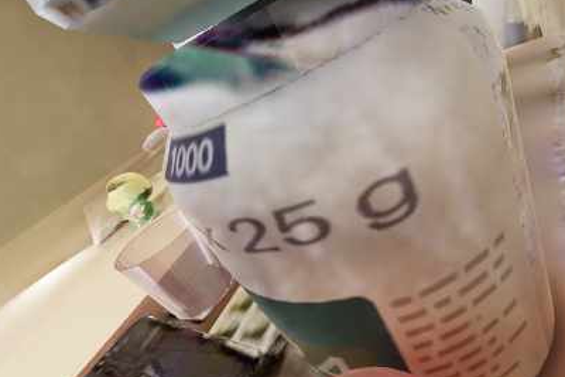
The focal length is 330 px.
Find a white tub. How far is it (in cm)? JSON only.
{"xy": [411, 134], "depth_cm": 7.2}
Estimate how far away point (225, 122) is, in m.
0.080
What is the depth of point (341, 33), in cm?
7.3
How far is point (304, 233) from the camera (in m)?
0.080
